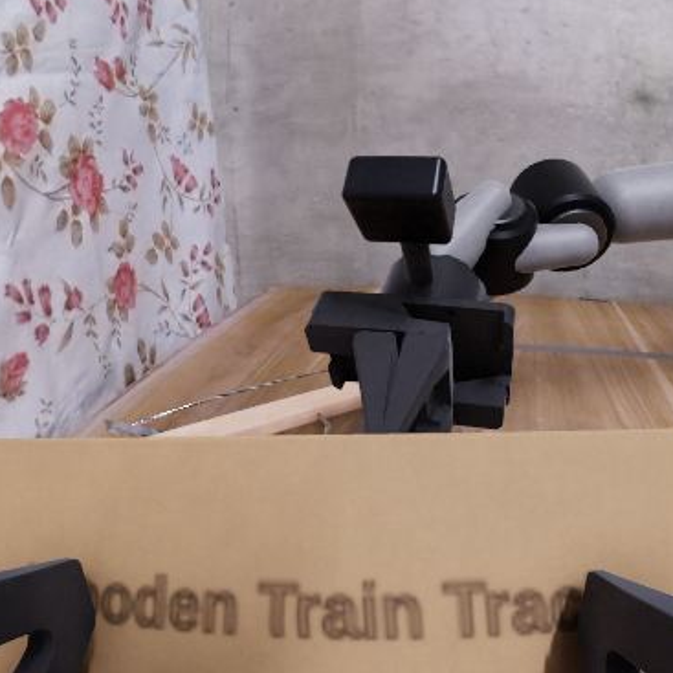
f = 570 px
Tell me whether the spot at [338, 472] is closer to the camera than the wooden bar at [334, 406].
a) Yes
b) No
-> a
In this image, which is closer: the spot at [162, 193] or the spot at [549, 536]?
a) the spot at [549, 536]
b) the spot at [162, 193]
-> a
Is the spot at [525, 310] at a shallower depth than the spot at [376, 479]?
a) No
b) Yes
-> a
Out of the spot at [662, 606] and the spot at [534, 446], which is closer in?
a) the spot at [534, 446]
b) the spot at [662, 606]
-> b
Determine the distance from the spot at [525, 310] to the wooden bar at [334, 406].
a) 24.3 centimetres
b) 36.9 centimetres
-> b
